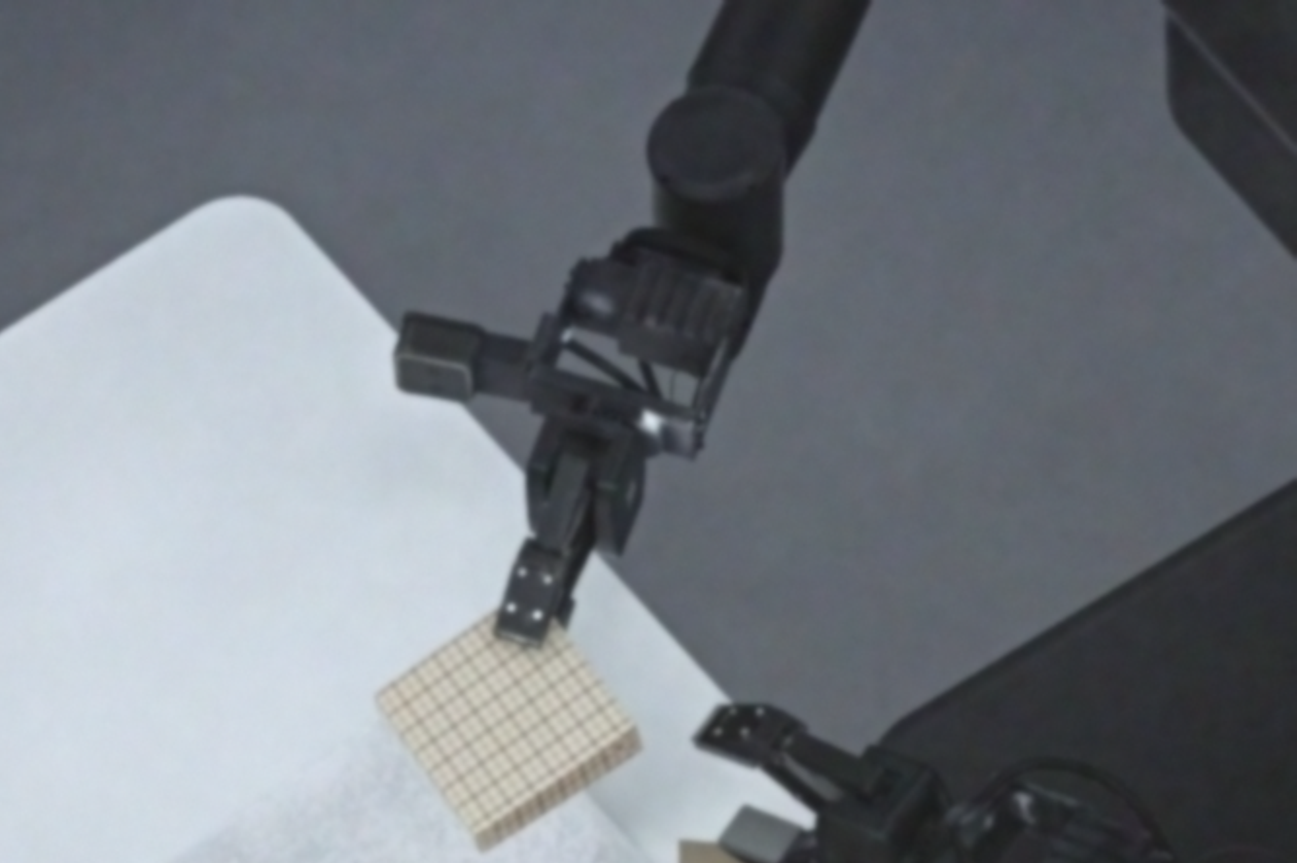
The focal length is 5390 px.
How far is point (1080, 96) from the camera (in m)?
4.327
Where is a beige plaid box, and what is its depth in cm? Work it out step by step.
Position in the image: (502, 741)
Edges: (426, 780), (589, 664)
Size in the image = √((589 - 426)² + (780 - 664)²) = 200 px
Physical size ≈ 10.7 cm
Distance = focal length · physical size / size in the image = 5390 · 10.7 / 200 = 288.4 cm
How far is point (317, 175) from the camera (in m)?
4.322
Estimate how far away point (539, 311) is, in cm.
424.3
